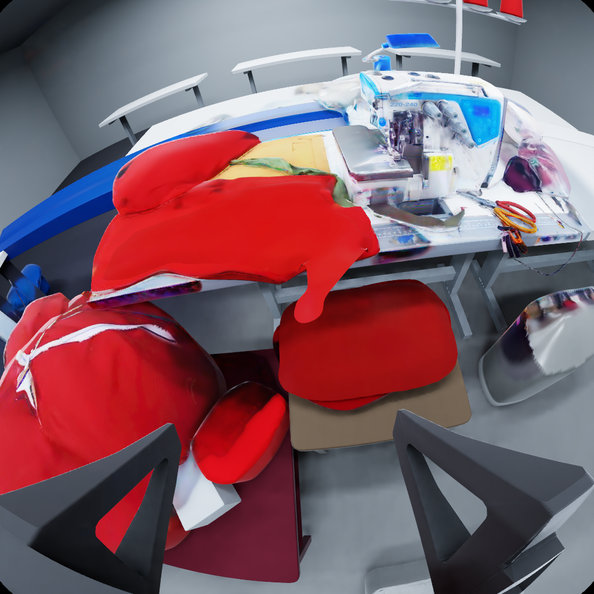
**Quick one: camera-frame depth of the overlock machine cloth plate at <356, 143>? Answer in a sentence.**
Along the camera's viewing axis, the overlock machine cloth plate at <356, 143> is 502 millimeters out.

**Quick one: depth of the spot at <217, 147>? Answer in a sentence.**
Along the camera's viewing axis, the spot at <217, 147> is 681 millimeters out.

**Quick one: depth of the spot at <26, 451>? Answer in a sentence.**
Along the camera's viewing axis, the spot at <26, 451> is 337 millimeters out.

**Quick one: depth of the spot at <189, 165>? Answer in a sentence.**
Along the camera's viewing axis, the spot at <189, 165> is 638 millimeters out.

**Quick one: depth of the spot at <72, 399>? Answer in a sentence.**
Along the camera's viewing axis, the spot at <72, 399> is 412 millimeters out.

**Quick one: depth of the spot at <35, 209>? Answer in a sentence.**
Along the camera's viewing axis, the spot at <35, 209> is 942 millimeters out.

